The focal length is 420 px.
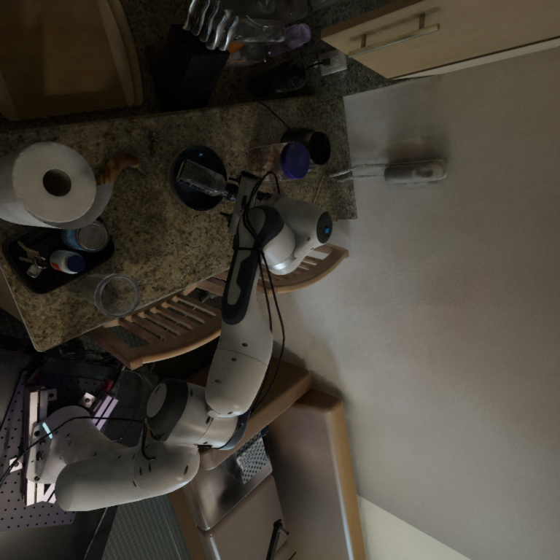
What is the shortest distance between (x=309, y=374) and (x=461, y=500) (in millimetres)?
885

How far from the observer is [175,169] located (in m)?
1.194

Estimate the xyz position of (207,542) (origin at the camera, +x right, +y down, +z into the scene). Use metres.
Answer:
(-0.376, 1.361, 2.155)

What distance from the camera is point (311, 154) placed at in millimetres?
1428

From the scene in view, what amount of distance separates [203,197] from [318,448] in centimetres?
148.7

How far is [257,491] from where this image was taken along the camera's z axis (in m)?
2.342

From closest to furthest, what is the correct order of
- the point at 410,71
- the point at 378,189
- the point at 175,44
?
the point at 410,71, the point at 175,44, the point at 378,189

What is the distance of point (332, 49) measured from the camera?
1477 mm

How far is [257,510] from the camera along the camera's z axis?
235.9 centimetres

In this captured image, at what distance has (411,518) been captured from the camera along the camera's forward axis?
2.144m

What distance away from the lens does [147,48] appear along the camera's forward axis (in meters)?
1.206

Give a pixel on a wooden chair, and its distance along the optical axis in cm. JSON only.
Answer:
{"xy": [211, 284], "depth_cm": 152.3}

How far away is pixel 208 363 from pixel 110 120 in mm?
1779

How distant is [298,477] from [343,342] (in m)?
0.877

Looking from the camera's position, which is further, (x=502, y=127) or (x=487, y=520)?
(x=487, y=520)

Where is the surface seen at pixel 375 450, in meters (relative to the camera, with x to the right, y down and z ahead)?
(0.494, 0.877, 2.143)

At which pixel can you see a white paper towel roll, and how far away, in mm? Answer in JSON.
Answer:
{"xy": [28, 197], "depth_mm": 707}

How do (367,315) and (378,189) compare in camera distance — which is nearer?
(378,189)

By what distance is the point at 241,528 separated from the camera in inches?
89.92
